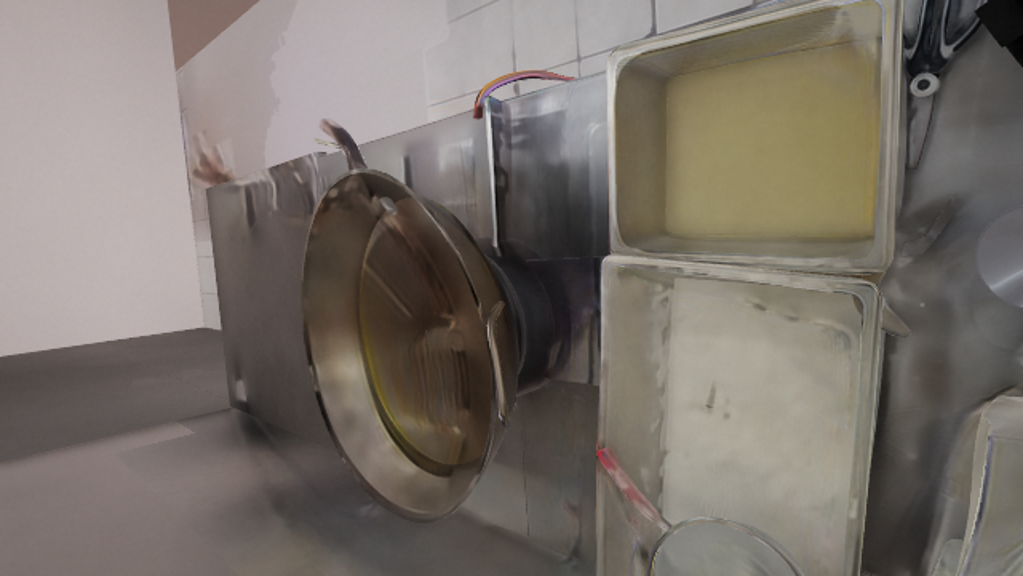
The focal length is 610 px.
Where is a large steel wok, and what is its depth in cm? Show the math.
Location: (440, 412)
Opposite edges: (396, 179), (427, 522)
Apparent size = √((427 - 396)² + (522 - 179)²) = 344 px
Physical size ≈ 53.0 cm
Distance = focal length · physical size / apparent size = 610 · 53.0 / 344 = 94.0 cm
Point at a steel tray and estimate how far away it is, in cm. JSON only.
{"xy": [689, 114], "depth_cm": 78.7}
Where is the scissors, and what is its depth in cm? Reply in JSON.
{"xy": [921, 98], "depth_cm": 64.2}
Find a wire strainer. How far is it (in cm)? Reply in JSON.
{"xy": [689, 554], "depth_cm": 78.4}
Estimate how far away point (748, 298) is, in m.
0.787
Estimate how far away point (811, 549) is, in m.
0.738
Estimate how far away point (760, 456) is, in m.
0.807
